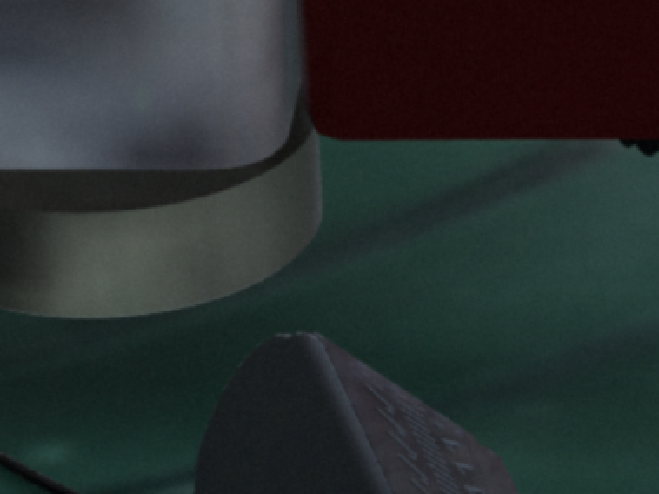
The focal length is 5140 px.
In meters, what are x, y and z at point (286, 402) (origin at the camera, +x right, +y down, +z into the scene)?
(-0.007, 0.024, 0.796)

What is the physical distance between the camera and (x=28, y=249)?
1064mm

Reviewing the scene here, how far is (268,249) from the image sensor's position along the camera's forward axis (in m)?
1.08

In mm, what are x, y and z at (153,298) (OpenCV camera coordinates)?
(-36, 11, 1067)

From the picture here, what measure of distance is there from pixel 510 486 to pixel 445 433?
13 mm

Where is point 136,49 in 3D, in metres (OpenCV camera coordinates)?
(-0.039, -0.040, 1.038)

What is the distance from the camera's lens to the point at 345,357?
805mm

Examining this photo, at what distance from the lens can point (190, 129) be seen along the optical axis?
1.04 meters

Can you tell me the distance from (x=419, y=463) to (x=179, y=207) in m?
0.28

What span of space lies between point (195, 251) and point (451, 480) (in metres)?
0.29

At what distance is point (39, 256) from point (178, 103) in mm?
48

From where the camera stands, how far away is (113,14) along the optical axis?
1.03 meters

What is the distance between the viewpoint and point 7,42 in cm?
104.0

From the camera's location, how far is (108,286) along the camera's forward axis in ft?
3.49

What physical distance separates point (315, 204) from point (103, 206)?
0.05m

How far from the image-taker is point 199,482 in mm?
813

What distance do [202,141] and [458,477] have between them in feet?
0.87

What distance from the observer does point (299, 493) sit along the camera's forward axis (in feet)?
2.54
